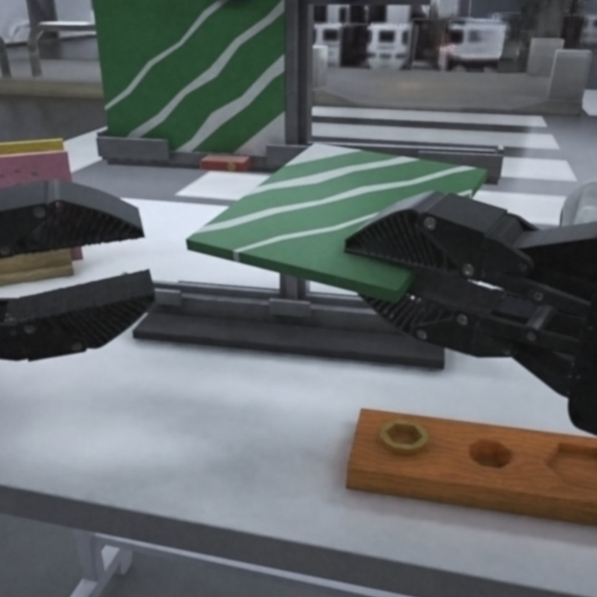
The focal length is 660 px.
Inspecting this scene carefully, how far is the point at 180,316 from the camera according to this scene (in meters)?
0.603

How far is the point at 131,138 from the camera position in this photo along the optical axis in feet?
1.770

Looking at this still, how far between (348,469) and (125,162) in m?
0.326

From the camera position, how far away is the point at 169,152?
53.9 cm

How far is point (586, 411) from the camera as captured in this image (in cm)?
27.6

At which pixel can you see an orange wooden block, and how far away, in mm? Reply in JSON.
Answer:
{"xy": [545, 466], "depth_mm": 400}

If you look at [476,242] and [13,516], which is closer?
[476,242]

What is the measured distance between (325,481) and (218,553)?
0.078 m

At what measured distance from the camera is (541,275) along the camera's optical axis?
0.916ft

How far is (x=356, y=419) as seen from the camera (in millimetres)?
477

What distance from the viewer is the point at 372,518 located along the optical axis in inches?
15.17

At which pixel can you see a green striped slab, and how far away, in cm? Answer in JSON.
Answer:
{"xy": [162, 64], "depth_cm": 51.5}

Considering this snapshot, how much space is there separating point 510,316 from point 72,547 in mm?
1287

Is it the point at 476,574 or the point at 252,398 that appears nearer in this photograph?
the point at 476,574

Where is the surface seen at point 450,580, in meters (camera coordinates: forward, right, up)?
(0.353, 0.082, -0.152)

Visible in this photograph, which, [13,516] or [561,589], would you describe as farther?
[13,516]

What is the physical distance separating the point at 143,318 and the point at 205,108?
0.197 metres

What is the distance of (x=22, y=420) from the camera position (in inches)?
18.66

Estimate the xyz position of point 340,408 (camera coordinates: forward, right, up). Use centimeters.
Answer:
(48.8, 3.1, -8.2)
